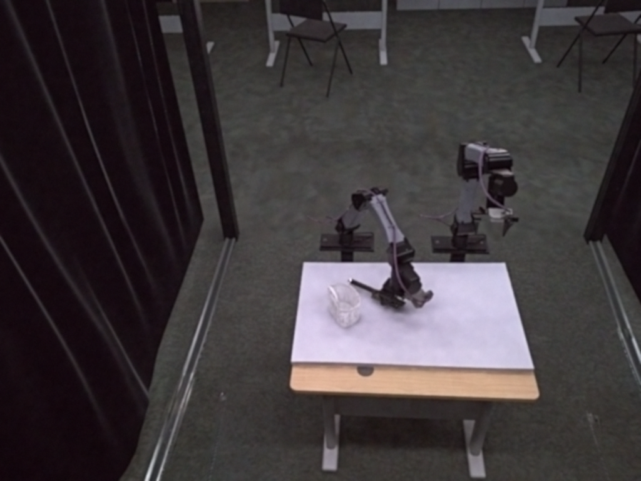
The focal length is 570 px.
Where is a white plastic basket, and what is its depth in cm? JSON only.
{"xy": [335, 312], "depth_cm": 201.0}
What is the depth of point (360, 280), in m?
2.183
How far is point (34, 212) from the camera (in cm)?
175.3
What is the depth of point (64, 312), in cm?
185.3
